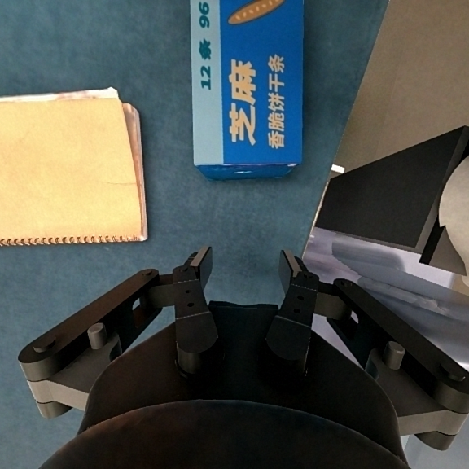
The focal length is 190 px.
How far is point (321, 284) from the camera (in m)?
0.11
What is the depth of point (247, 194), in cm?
22.0
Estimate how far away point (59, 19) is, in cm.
20.5
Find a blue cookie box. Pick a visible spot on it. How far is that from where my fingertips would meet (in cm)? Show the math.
Where the fingertips would meet: pixel (245, 261), depth ≈ 15.2 cm
Blue cookie box: pixel (265, 115), depth ≈ 16.5 cm
Ahead = object depth - fingertip depth = 16.5 - 15.2 = 1.3 cm
Right of the fingertips ≈ 1.7 cm
Down from the fingertips ≈ -12.3 cm
Straight-line distance = √(ahead² + right² + down²) = √(1.3² + 1.7² + (-12.3)²) = 12.5 cm
